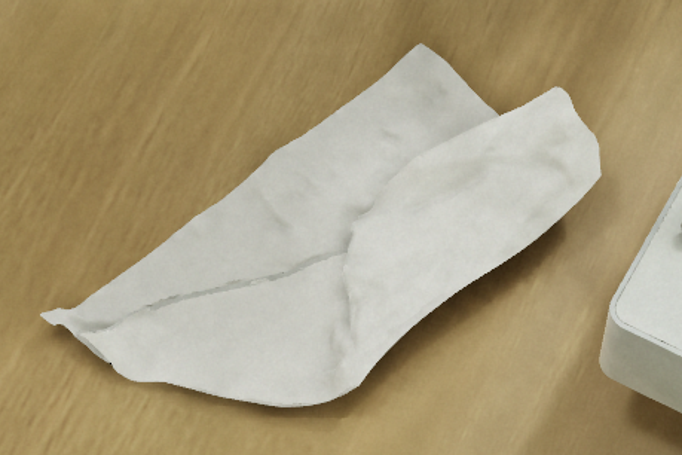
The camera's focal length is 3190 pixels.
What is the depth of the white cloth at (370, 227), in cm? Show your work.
Physical size ≈ 18.5 cm
Edges: (154, 382), (562, 90)
Size in pixels = √((562 − 154)² + (382 − 90)²) = 502 px
Distance = focal length × physical size ÷ size in pixels = 3190 × 18.5 ÷ 502 = 117.6 cm
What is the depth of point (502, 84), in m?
1.228
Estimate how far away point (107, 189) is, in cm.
120.9
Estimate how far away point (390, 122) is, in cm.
121.9
